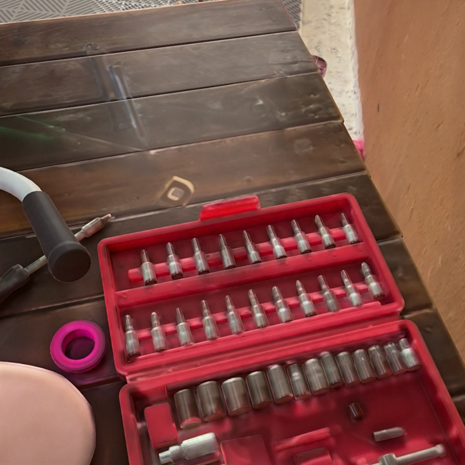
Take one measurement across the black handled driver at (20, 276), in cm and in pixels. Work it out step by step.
Physical size ≈ 1.7 cm
Edges: (12, 266), (25, 283)
Size in pixels = sqrt((25 - 12)^2 + (283 - 266)^2) = 21 px
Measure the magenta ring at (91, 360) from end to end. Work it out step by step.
Physical size ≈ 4.3 cm
Edges: (50, 346), (106, 346)
Size in pixels = 106 - 50 = 56 px
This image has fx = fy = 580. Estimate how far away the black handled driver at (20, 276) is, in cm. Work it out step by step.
Distance = focal length * physical size / size in pixels = 580 * 1.7 / 21 = 47.0 cm
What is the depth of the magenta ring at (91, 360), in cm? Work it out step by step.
Distance = focal length * physical size / size in pixels = 580 * 4.3 / 56 = 44.5 cm
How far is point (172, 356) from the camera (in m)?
0.440
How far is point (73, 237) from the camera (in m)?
0.453
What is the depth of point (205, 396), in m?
0.421
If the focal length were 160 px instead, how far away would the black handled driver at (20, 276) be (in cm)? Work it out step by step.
Distance = focal length * physical size / size in pixels = 160 * 1.7 / 21 = 13.0 cm
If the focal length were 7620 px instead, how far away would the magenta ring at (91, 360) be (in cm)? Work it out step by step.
Distance = focal length * physical size / size in pixels = 7620 * 4.3 / 56 = 585.1 cm
